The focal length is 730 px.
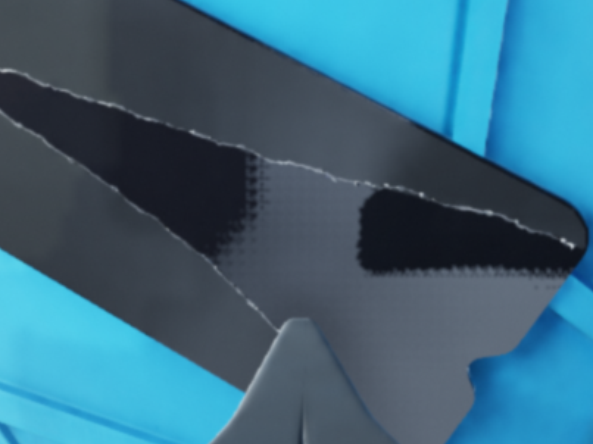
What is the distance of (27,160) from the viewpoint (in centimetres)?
14.3

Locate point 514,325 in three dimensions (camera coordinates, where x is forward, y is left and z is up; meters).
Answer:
(0.118, -0.035, -0.017)

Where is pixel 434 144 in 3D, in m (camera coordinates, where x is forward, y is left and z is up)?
(0.107, -0.021, 0.012)

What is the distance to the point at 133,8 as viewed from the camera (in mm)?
116

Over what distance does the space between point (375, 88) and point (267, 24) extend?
2.0 cm

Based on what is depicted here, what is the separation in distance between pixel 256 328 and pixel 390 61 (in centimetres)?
6.0

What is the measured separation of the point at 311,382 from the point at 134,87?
0.062m

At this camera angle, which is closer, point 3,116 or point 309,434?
point 309,434

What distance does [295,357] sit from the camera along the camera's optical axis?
0.313 ft

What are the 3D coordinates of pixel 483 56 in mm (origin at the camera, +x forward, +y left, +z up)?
(99, -26, 23)

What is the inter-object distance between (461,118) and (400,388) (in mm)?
54

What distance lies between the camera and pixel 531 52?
0.098 m

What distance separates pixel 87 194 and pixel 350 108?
0.191ft

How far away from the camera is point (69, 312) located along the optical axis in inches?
6.51

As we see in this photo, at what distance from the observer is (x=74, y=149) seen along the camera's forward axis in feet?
0.448

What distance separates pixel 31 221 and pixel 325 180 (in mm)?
67

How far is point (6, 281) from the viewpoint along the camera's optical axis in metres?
0.169

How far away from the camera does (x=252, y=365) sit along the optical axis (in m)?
0.147

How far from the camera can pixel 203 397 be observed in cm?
16.2
